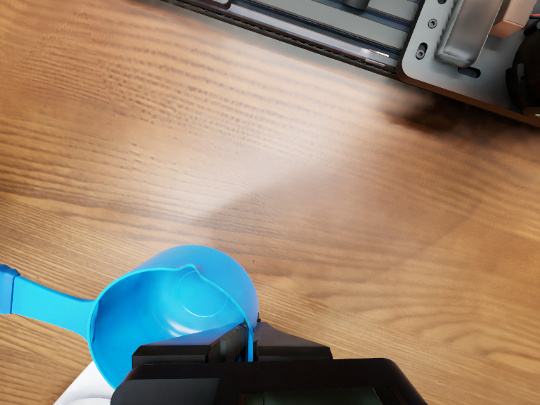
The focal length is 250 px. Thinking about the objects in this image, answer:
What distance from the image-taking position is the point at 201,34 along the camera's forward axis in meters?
0.212

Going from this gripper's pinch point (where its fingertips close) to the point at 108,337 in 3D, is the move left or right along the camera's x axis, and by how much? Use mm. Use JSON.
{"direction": "left", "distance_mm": 80}

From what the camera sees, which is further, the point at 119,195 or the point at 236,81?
the point at 119,195

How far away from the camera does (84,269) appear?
0.253 m

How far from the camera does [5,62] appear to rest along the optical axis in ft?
0.735

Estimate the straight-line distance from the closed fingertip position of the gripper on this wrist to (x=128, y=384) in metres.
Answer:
0.090

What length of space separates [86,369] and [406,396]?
309mm

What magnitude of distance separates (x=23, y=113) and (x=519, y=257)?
0.471 meters

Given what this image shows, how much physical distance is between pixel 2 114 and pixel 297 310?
33.2 cm

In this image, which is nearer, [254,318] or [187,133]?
[254,318]

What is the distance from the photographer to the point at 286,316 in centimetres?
25.0

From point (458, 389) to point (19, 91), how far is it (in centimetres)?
50.7

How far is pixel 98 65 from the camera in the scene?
220mm

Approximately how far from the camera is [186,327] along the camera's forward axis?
0.580 ft

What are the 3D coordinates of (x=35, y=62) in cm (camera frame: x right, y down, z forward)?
(-20.8, -12.4, 22.3)

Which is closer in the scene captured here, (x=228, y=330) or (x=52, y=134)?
(x=228, y=330)

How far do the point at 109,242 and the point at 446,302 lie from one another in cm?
33.1

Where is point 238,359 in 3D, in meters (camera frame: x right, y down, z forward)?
(-0.015, 0.072, 0.115)

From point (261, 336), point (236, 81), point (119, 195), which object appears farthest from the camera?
point (119, 195)

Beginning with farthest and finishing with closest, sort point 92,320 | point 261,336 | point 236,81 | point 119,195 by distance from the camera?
point 119,195, point 236,81, point 92,320, point 261,336

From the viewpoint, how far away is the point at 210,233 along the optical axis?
0.240 m

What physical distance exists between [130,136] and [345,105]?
193mm

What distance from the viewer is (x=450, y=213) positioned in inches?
8.88

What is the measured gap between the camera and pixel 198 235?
0.791 ft

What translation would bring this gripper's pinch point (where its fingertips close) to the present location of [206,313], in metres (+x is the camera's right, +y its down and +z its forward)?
(-0.035, 0.004, 0.035)

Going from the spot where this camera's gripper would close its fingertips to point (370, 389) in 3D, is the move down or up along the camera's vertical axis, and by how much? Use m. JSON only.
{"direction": "up", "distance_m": 0.033}

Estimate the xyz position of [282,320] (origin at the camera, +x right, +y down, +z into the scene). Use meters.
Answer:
(0.012, 0.118, 0.251)
